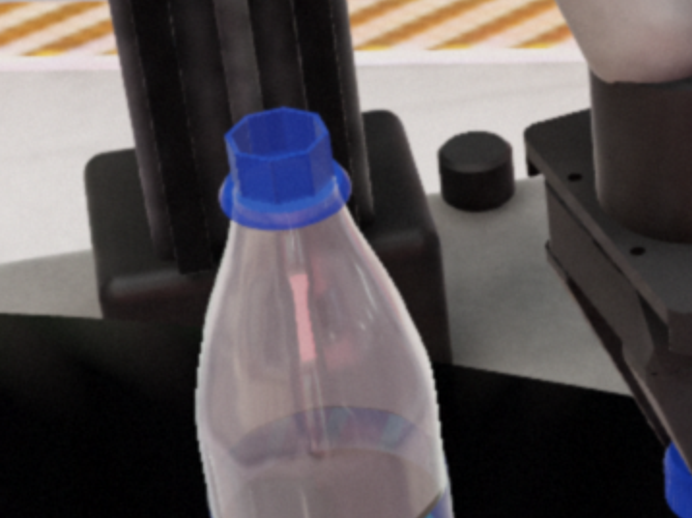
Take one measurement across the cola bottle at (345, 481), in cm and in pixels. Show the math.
Actual size ≈ 6.2 cm
Edges: (208, 502), (448, 466)
Size in pixels = sqrt((448 - 208)^2 + (502 - 466)^2) = 243 px
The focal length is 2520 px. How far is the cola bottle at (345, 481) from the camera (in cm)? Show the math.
Depth = focal length * actual size / size in pixels = 2520 * 6.2 / 243 = 64.3 cm
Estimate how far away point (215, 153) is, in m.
1.133
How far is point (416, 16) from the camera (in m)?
1.919
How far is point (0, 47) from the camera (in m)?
1.900
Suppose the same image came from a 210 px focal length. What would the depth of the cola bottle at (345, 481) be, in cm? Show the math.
Depth = focal length * actual size / size in pixels = 210 * 6.2 / 243 = 5.4 cm
